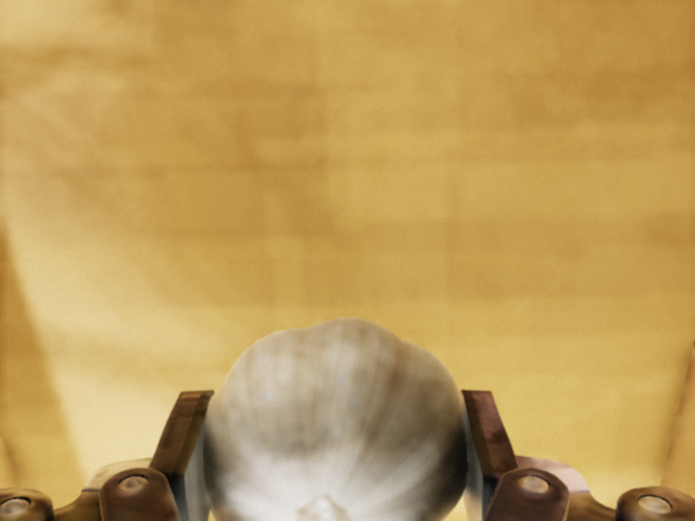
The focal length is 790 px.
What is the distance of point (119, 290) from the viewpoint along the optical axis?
24.4 centimetres

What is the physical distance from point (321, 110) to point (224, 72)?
27 mm

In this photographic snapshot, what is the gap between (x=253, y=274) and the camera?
9.43 inches

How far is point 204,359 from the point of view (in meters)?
0.26

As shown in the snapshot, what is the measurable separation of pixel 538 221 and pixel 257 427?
0.372ft

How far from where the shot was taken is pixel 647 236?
0.752 feet

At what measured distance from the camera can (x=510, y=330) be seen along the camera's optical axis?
0.816 ft

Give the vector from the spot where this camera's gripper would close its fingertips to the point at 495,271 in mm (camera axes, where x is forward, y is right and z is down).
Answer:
(52, 47, -35)

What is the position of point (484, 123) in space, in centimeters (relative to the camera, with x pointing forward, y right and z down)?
(21.2, 3.7, -3.7)

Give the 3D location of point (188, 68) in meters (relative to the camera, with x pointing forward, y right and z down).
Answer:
(0.206, -0.042, -0.050)

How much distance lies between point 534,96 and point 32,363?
7.07 inches

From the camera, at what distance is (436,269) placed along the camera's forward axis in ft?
0.78

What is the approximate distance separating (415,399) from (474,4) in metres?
0.10

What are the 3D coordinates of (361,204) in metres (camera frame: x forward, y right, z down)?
(0.226, 0.004, -0.016)

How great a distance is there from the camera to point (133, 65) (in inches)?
8.09

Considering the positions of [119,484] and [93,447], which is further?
[93,447]

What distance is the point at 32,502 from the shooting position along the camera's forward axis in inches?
5.15

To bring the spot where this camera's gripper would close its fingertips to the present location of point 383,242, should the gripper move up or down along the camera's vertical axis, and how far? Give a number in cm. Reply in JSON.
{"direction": "up", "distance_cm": 4.3}

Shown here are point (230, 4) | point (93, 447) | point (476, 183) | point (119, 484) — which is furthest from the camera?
point (93, 447)

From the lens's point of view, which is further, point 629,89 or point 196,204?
point 196,204

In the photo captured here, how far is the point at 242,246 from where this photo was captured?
234 millimetres

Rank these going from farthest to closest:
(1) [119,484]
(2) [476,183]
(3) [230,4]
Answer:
(2) [476,183] → (3) [230,4] → (1) [119,484]

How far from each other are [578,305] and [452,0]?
10.2 cm

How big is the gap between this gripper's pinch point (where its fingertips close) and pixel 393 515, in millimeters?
38

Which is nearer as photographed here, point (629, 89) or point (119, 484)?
point (119, 484)

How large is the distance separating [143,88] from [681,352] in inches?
7.18

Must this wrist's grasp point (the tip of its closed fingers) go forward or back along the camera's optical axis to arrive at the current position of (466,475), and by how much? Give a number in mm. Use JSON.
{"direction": "back", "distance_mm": 20}
